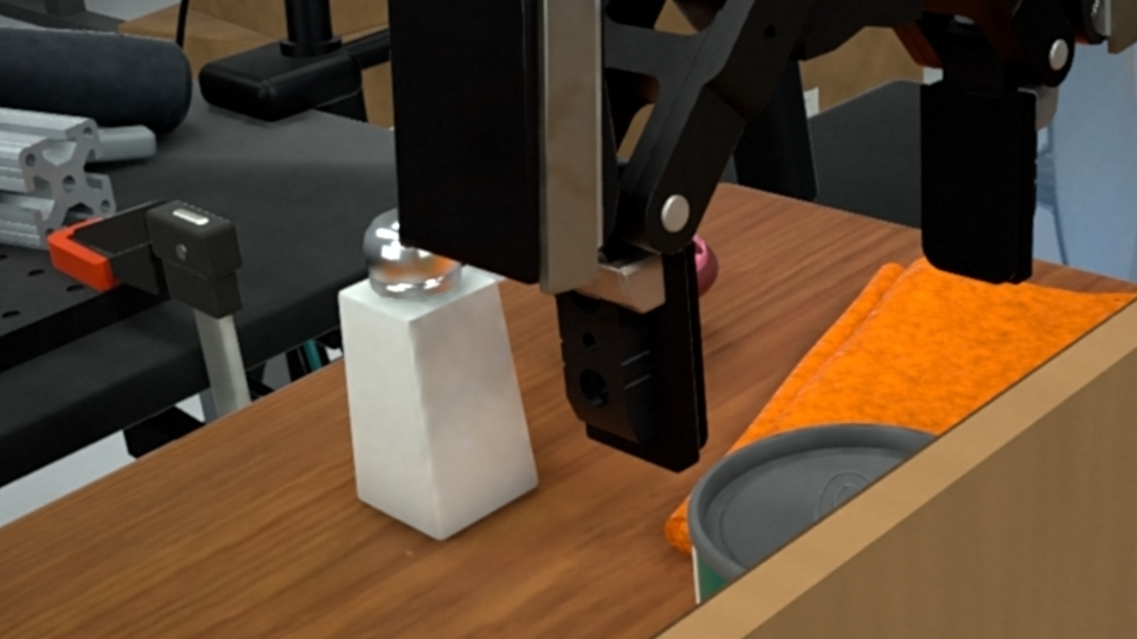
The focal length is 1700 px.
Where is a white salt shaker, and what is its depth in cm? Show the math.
Location: (453, 422)
Edge pixels: (390, 210), (457, 531)
Span in pixels = √((457 − 390)² + (531 − 210)²) = 328 px
True span ≈ 8.4 cm
Depth = focal length × true span ÷ span in pixels = 1700 × 8.4 ÷ 328 = 43.5 cm
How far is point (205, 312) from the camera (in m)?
0.569
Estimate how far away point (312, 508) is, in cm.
45.4
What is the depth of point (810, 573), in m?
0.109
